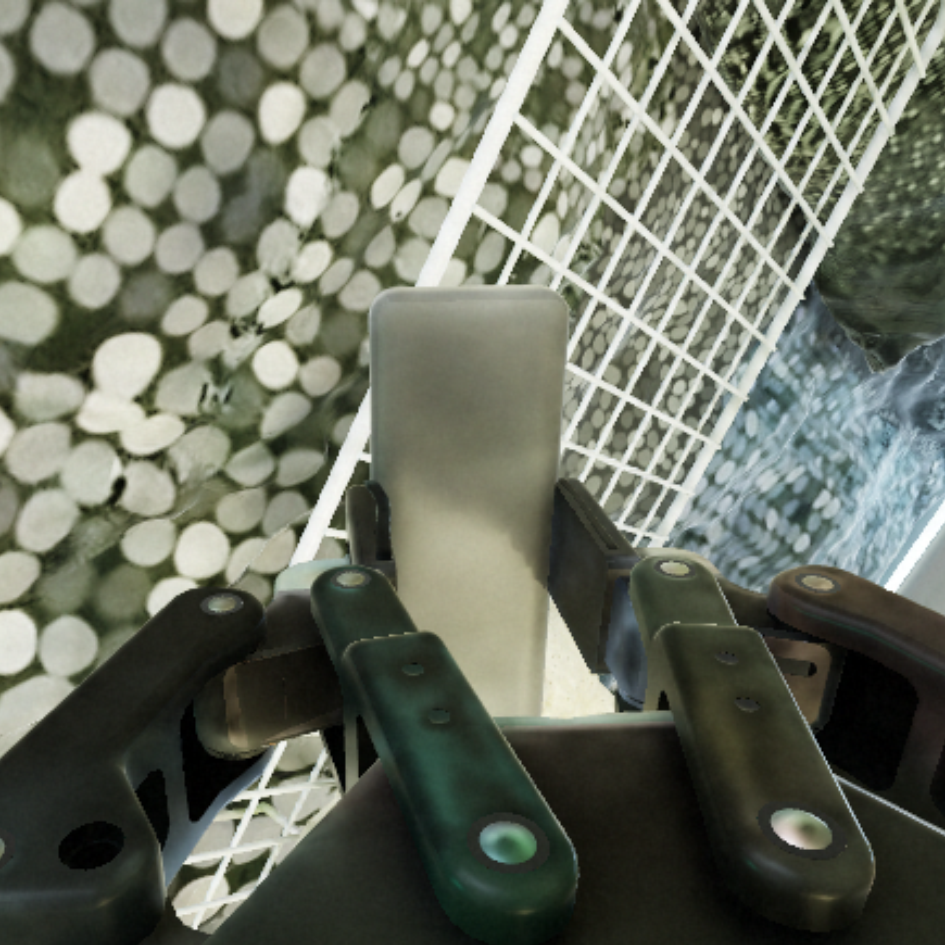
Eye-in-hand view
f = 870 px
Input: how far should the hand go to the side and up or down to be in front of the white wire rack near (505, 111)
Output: right by 0.028 m and up by 0.076 m
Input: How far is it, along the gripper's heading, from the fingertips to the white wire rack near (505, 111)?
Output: 0.117 m
